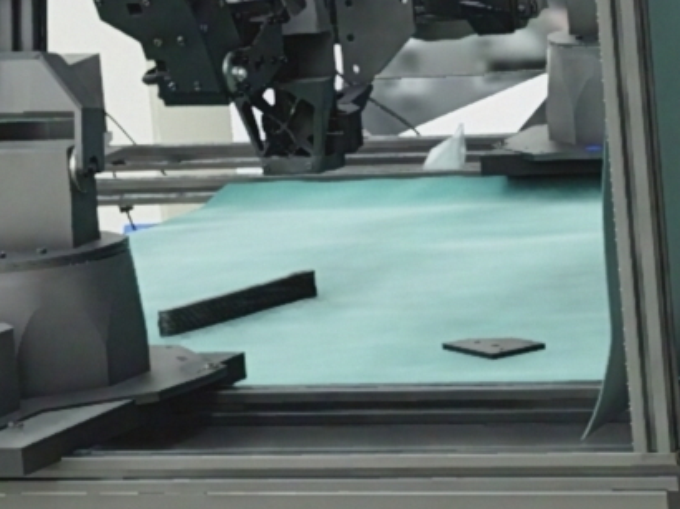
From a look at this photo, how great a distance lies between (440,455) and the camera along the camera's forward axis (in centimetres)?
254.8

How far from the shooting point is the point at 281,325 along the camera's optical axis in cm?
311.6

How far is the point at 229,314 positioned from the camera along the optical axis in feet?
10.338

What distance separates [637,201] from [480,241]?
93.6cm

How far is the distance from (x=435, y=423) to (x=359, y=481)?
0.576 feet

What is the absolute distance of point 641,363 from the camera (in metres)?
2.492

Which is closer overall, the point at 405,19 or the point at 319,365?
the point at 319,365

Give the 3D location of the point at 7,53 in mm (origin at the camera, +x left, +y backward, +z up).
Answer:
(183, -2772, 111)

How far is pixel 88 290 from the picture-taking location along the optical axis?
8.997ft

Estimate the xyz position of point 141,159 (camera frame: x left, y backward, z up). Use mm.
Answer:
(156, -3960, 74)

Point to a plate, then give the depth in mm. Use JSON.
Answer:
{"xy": [390, 25], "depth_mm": 3185}

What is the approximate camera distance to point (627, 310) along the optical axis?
2.485 m

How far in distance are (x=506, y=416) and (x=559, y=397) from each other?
1.33 inches

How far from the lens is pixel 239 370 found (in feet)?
9.289

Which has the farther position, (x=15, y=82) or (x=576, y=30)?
(x=576, y=30)

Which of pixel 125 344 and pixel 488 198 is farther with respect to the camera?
pixel 488 198

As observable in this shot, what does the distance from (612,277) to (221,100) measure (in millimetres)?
522

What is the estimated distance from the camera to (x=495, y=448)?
2.549 m
